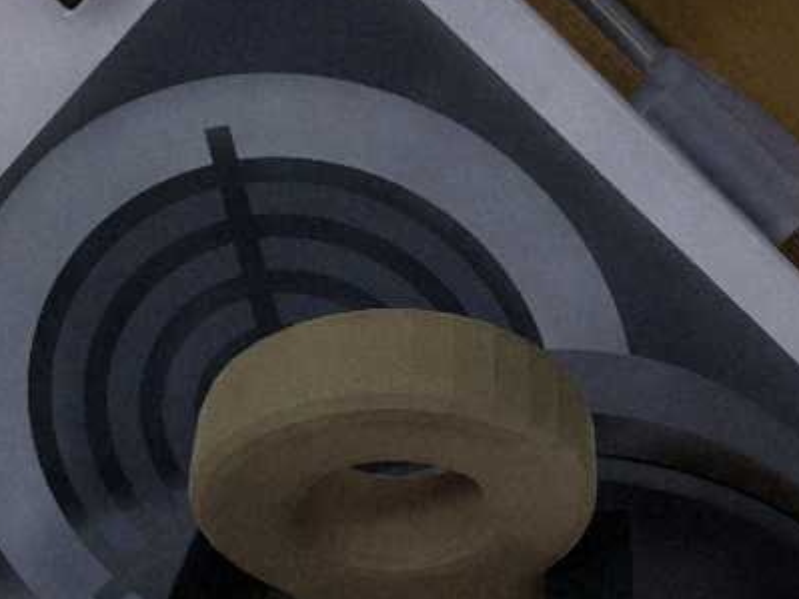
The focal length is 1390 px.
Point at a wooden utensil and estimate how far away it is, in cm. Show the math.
Pixel: (429, 549)
Edges: (198, 525), (586, 525)
Span in the image = 586 - 198 = 388 px
Physical span: about 2.7 cm
Distance = focal length * physical span / span in the image = 1390 * 2.7 / 388 = 9.7 cm
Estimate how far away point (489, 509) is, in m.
0.099
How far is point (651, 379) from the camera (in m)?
0.214
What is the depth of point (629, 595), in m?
0.103
